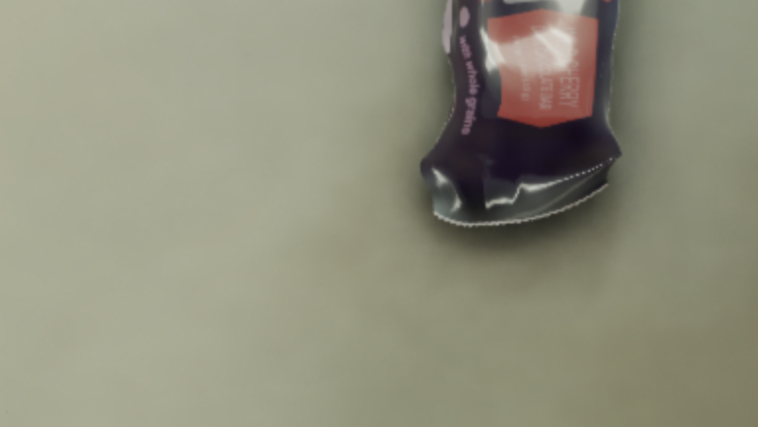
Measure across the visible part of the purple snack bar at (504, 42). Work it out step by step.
Actual span ≈ 4.6 cm
Edge pixels: (442, 40), (613, 46)
Apparent span = sqrt((613 - 442)^2 + (46 - 40)^2) = 171 px
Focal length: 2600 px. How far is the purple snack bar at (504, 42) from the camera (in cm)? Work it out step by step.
Distance = focal length * actual span / apparent span = 2600 * 4.6 / 171 = 69.9 cm
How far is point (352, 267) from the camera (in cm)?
66.4
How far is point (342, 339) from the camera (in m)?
0.652
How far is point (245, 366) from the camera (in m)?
0.649
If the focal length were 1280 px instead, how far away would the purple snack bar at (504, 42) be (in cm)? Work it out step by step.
Distance = focal length * actual span / apparent span = 1280 * 4.6 / 171 = 34.4 cm
